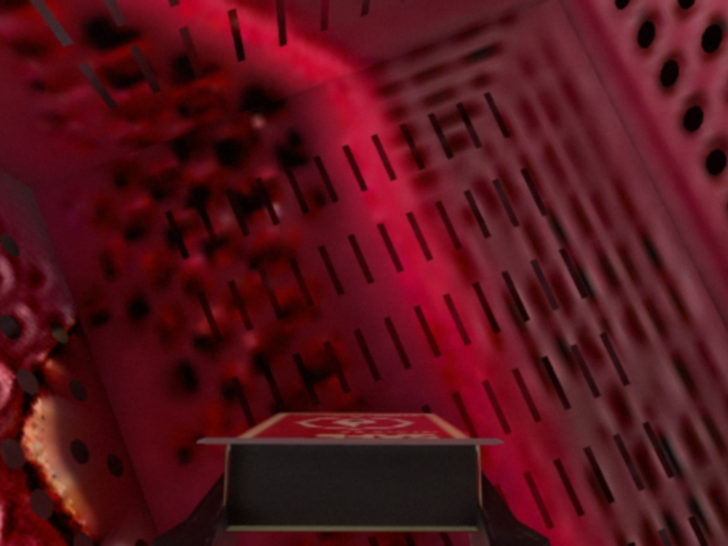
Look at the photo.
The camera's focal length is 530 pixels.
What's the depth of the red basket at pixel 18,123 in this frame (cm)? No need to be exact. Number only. 22
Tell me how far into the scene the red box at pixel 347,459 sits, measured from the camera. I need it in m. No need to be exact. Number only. 0.12
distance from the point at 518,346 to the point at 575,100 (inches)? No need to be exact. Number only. 5
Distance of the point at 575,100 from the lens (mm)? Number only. 262
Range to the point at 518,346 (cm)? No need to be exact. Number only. 24
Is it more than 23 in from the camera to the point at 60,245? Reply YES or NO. NO
